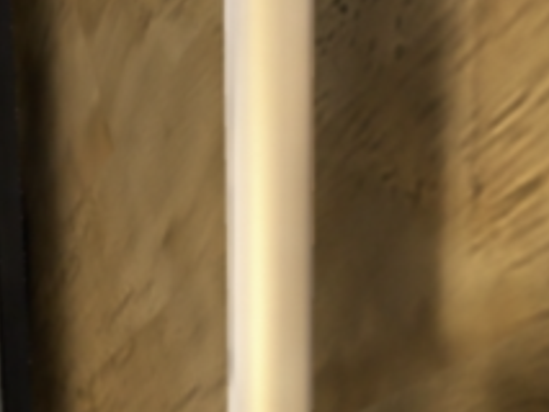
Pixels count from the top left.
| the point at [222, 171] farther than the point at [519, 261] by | 6.8 centimetres |
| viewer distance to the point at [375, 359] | 17.1 centimetres |
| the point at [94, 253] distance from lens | 27.2 centimetres |
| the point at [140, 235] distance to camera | 24.6 centimetres |
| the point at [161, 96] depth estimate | 23.0 centimetres |
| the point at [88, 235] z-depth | 27.4 centimetres |
